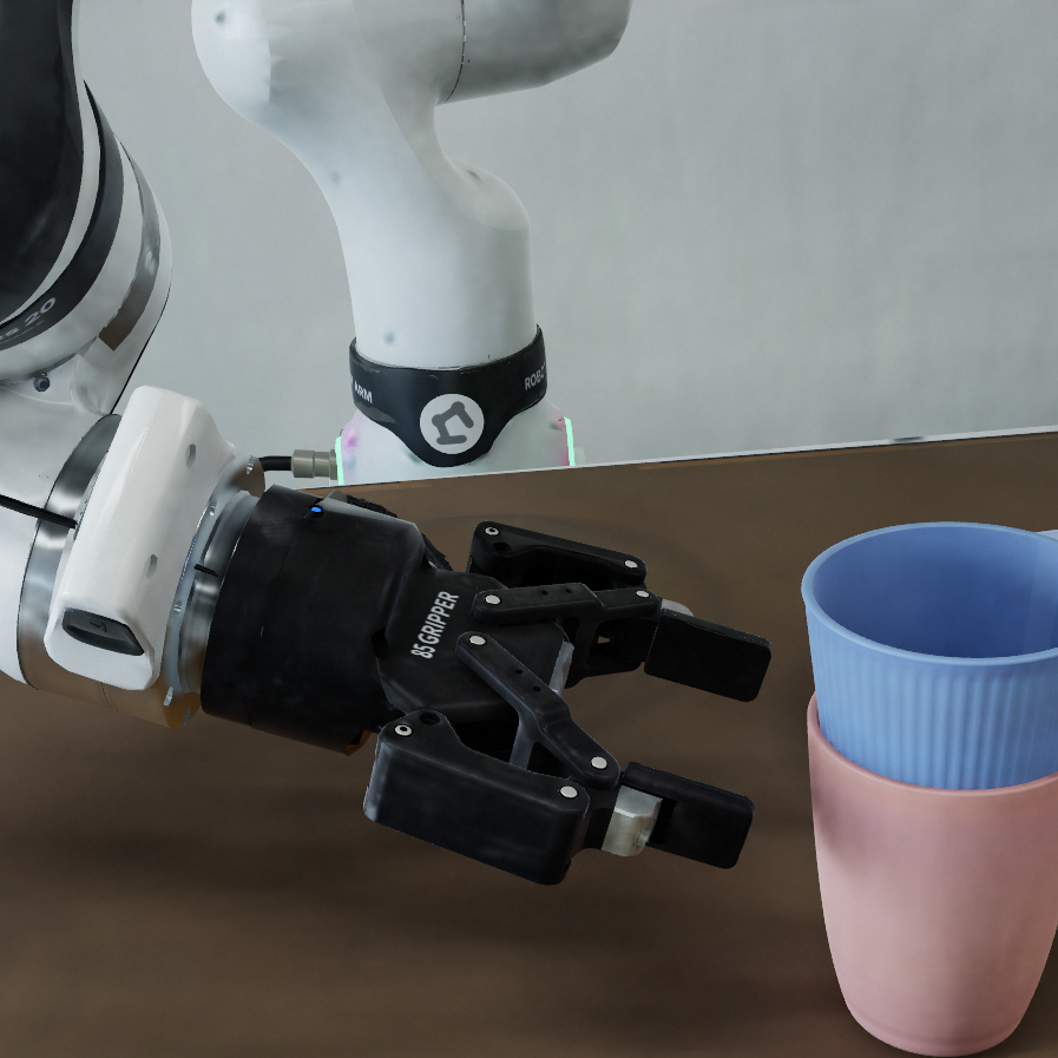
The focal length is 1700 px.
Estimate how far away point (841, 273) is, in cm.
149.4
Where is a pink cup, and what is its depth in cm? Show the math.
Location: (911, 957)
Edges: (817, 859), (1056, 925)
Size in the image = √((1056 − 817)² + (925 − 859)²) = 248 px
Physical size ≈ 6.8 cm
Distance = focal length × physical size / size in the image = 1700 × 6.8 / 248 = 46.6 cm
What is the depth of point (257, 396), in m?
1.540
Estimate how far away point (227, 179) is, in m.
1.451
